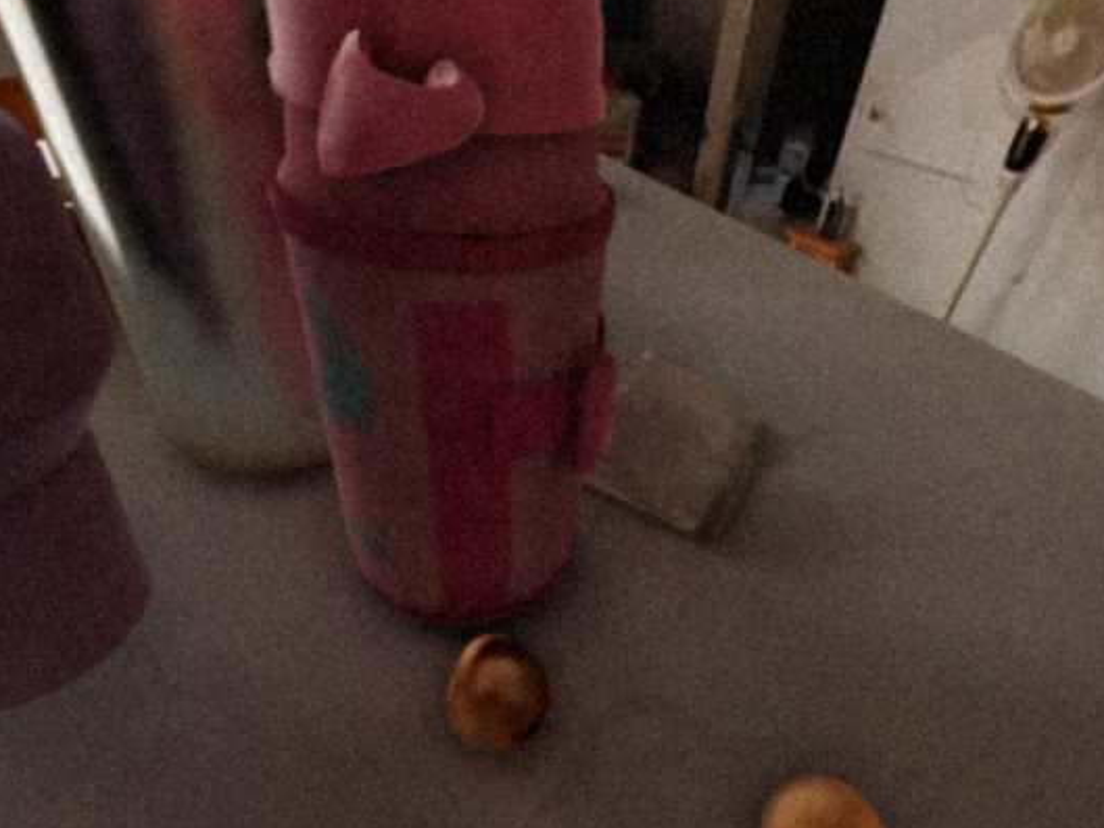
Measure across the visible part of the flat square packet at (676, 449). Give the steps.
Real size: about 7.2 cm
Edges: (649, 512), (709, 379)
Apparent size = sqrt((709 - 649)^2 + (512 - 379)^2) = 146 px
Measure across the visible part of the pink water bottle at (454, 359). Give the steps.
Real size: about 8.3 cm
Edges: (311, 363), (611, 356)
Apparent size = sqrt((611 - 311)^2 + (363 - 356)^2) = 300 px
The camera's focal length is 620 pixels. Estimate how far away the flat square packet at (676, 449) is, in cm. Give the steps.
Depth = focal length * real size / apparent size = 620 * 7.2 / 146 = 30.6 cm
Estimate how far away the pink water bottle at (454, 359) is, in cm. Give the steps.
Depth = focal length * real size / apparent size = 620 * 8.3 / 300 = 17.2 cm
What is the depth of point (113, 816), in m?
0.166
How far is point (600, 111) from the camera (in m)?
0.151
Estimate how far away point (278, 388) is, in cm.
25.0
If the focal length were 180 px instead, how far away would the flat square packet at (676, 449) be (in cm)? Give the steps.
Depth = focal length * real size / apparent size = 180 * 7.2 / 146 = 8.9 cm
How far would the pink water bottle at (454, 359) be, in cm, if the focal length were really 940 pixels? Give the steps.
Depth = focal length * real size / apparent size = 940 * 8.3 / 300 = 26.0 cm
